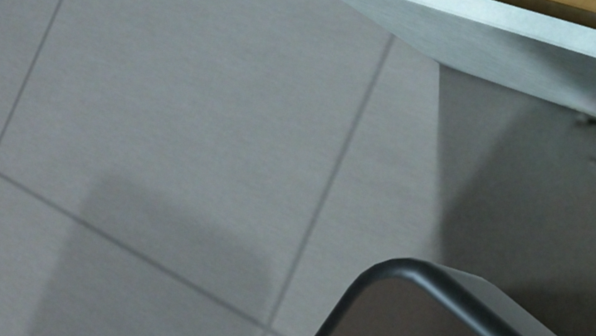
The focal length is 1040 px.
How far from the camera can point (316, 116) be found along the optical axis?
1354mm

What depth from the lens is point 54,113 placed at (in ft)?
5.281

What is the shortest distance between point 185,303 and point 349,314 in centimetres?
46.8

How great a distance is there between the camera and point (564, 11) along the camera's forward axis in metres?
0.836

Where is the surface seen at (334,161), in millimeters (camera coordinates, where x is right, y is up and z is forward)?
(47, 8, 1325)

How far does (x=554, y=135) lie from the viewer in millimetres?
1179

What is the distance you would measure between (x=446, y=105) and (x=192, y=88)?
1.297ft

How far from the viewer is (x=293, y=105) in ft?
4.517

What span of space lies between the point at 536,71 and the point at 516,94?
0.214 metres

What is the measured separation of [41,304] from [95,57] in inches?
14.87

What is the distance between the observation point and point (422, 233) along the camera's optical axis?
1.241 m

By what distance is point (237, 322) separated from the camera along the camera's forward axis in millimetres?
1352

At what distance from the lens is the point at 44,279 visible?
1547 mm

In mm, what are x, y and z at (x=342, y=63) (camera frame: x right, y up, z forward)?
(58, 136, 1350)

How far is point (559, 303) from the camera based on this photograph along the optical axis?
1.138 meters

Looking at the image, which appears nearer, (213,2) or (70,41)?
(213,2)

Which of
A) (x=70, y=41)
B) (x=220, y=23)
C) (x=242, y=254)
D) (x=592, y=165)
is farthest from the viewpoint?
(x=70, y=41)

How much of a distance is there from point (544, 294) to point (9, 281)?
831 mm

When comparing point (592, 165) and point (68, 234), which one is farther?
point (68, 234)

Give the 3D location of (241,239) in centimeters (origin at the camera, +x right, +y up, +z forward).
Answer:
(-7.5, -9.3, 137.7)

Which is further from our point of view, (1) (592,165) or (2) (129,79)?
(2) (129,79)

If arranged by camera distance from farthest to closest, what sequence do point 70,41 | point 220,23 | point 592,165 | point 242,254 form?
point 70,41, point 220,23, point 242,254, point 592,165

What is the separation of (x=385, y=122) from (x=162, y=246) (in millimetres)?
370
